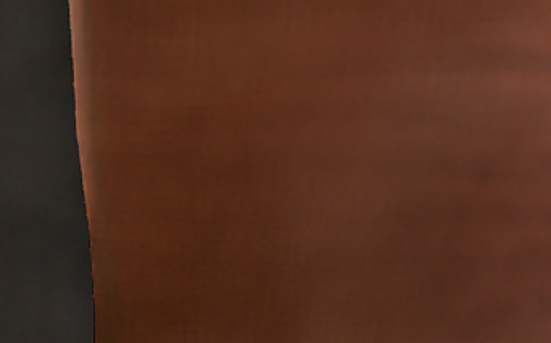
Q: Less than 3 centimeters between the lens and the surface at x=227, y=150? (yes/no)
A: No.
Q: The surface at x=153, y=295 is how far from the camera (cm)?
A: ~6.1 centimeters.
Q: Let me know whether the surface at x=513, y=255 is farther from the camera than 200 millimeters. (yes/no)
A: No.
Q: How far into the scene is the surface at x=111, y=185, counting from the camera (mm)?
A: ~56 millimeters.
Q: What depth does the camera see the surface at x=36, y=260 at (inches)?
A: ~3.5 inches.
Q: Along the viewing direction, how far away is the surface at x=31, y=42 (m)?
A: ~0.078 meters.
